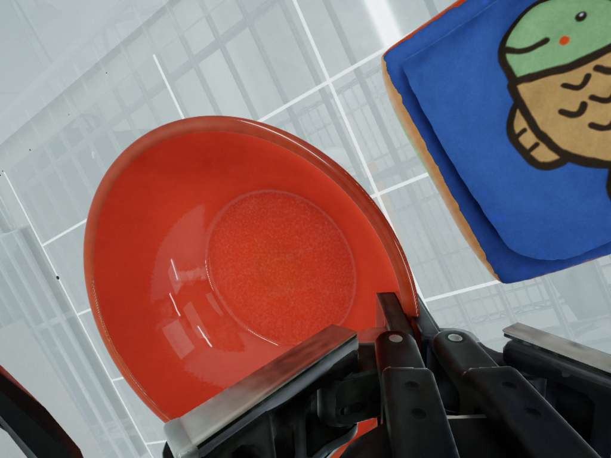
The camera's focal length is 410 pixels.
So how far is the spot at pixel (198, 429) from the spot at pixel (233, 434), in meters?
Somewhere around 0.008 meters.
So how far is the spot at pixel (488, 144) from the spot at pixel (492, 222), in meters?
Somewhere around 0.020 meters.
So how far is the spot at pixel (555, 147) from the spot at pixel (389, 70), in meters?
Somewhere around 0.046 meters.
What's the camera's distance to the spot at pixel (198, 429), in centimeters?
The depth is 8.0 centimeters.
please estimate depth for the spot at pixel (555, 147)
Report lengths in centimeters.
I'd estimate 9.6 centimeters.
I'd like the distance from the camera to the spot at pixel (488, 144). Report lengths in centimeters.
Close to 10.1 centimeters.
